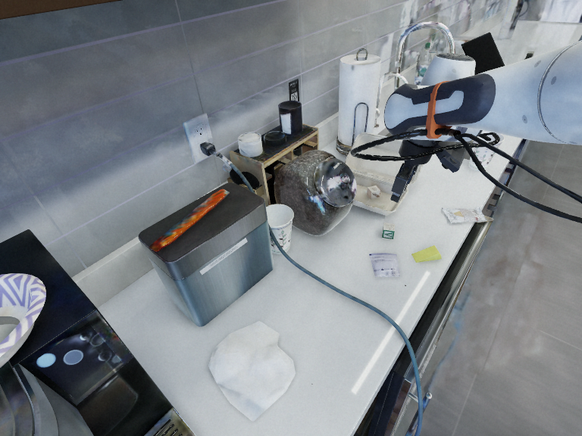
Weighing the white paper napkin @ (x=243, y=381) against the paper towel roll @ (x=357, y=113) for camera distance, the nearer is the white paper napkin.
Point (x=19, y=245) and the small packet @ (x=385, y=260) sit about 722 millimeters from each other.
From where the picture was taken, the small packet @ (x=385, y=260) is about 814 millimeters away.
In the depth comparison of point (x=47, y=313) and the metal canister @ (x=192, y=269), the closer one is point (x=47, y=313).
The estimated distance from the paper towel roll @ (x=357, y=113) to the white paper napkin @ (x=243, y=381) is 915 millimeters.
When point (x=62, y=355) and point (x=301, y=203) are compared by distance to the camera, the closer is point (x=62, y=355).
